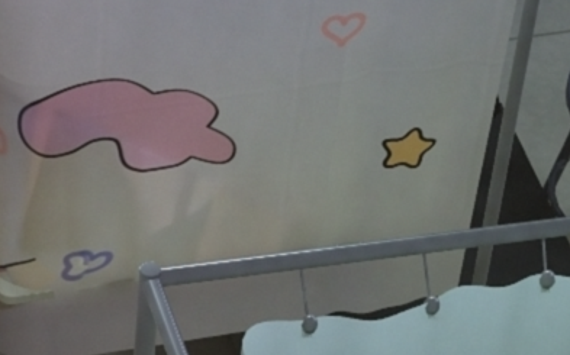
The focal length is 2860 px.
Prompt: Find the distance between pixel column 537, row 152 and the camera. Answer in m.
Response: 5.73

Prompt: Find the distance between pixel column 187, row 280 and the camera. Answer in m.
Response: 2.88

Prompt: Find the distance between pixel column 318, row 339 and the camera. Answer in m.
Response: 2.93

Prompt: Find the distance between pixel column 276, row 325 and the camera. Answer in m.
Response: 2.90

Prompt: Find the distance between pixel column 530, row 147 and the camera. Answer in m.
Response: 5.74

